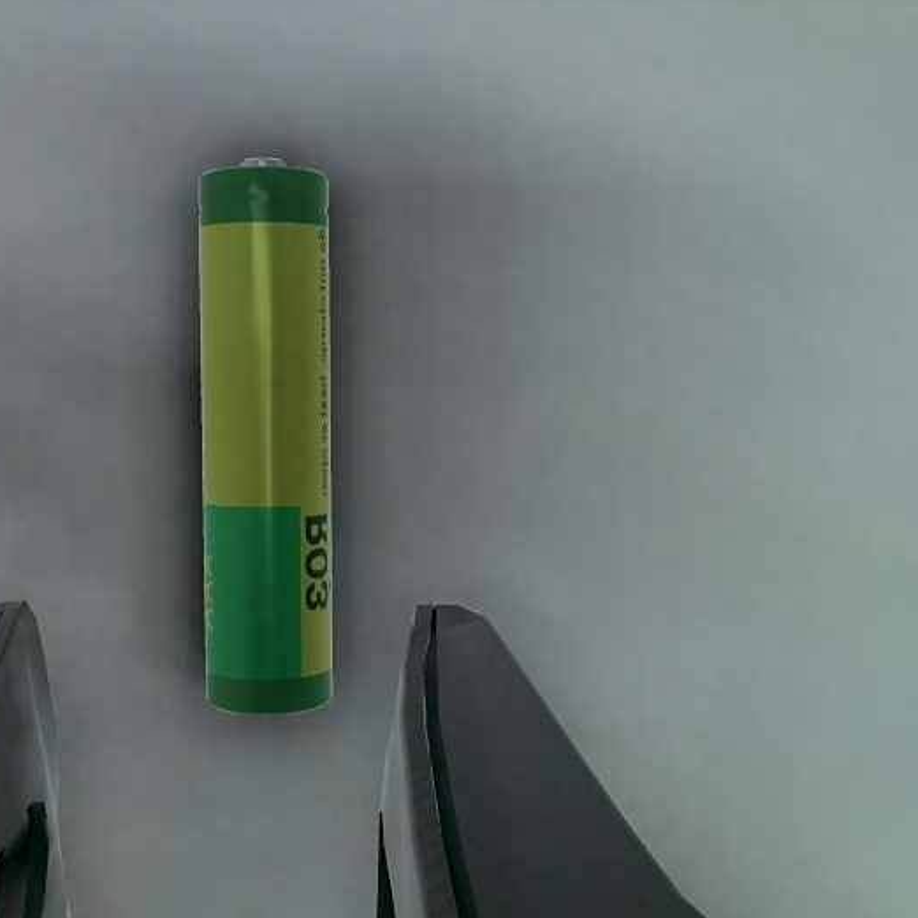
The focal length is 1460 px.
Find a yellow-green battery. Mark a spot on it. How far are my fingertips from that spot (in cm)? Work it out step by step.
Where the fingertips would meet: pixel (216, 697), depth ≈ 8.9 cm
Yellow-green battery: pixel (291, 611), depth ≈ 11.4 cm
Forward = object depth - fingertip depth = 11.4 - 8.9 = 2.5 cm
Right of the fingertips ≈ 0.3 cm
Down from the fingertips ≈ -0.3 cm
Total distance = √(forward² + right² + down²) = √(2.5² + 0.3² + (-0.3)²) = 2.5 cm
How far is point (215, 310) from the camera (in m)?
0.11
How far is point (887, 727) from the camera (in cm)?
12.7
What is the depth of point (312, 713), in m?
0.12
